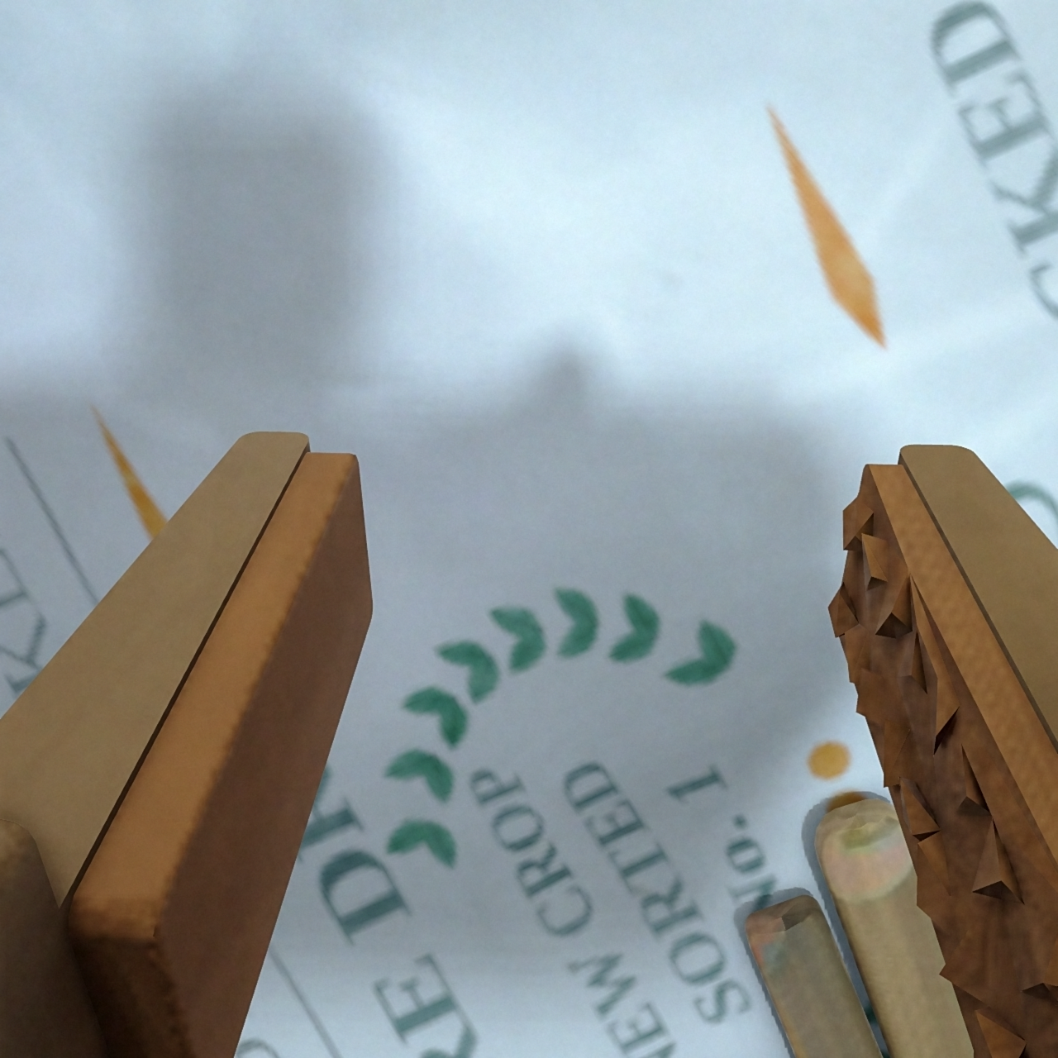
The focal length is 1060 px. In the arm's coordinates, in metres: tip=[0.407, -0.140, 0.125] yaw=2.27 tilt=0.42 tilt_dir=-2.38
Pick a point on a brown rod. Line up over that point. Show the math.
Brown rod: pixel (834, 1019)
Spot straight below the gripper: (608, 460)
Error right in the picture ~ 0.037 m
Error up in the picture ~ -0.086 m
Picture right, in the arm's axes = (cos(yaw), sin(yaw)) = (cos(2.27), sin(2.27)) = (-0.644, 0.765)
Picture up, in the arm's axes = (-sin(yaw), cos(yaw)) = (-0.765, -0.644)
Move = error right * picture right + error up * picture up = 0.037 * (-0.644, 0.765) + (-0.086) * (-0.765, -0.644) = (0.042, 0.084) m
Target = tip + move = (0.407, -0.140) + (0.042, 0.084) = (0.449, -0.056) m
Distance to move = sqrt(0.042**2 + 0.084**2) = 0.094 m
Lined up before moving (within 0.02 m)? 0.094 >= 0.02, so no
